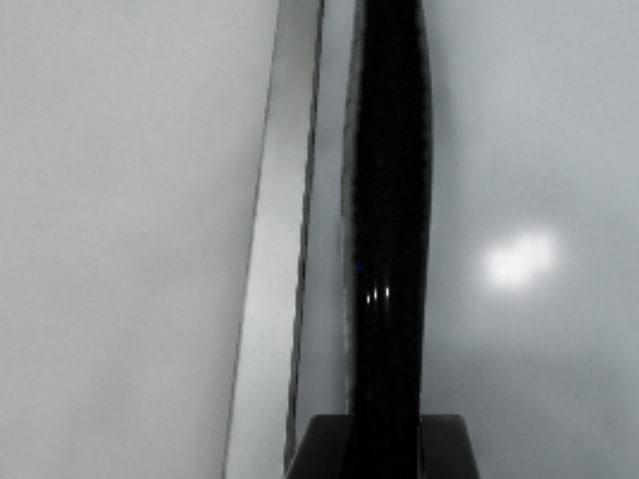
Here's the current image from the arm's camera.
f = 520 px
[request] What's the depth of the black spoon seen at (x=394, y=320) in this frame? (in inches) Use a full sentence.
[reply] The image puts the black spoon seen at (x=394, y=320) at a depth of 3.7 inches.
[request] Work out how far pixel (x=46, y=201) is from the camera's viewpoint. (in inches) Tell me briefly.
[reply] Pixel (x=46, y=201) lies at roughly 6.2 inches from the camera.
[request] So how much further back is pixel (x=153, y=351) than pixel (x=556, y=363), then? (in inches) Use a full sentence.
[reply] Taking pixel (x=556, y=363) as the reference, pixel (x=153, y=351) is farther away by 1.2 inches.
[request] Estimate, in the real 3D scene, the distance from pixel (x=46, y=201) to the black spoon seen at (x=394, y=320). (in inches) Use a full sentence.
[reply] The real-world distance between pixel (x=46, y=201) and the black spoon seen at (x=394, y=320) is approximately 4.3 inches.
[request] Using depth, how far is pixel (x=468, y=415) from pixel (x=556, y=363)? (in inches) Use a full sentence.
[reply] Measured in 3D, the distance from pixel (x=468, y=415) to pixel (x=556, y=363) is 0.8 inches.
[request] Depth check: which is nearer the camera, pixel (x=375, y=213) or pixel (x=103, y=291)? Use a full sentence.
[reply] In this photo, of pixel (x=375, y=213) and pixel (x=103, y=291), the one closer to the camera is pixel (x=375, y=213).
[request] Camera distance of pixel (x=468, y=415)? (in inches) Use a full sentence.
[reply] From where the picture was taken, pixel (x=468, y=415) is about 4.4 inches away.
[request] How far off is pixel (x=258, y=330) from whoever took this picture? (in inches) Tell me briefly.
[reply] Pixel (x=258, y=330) sits 4.7 inches from the camera.
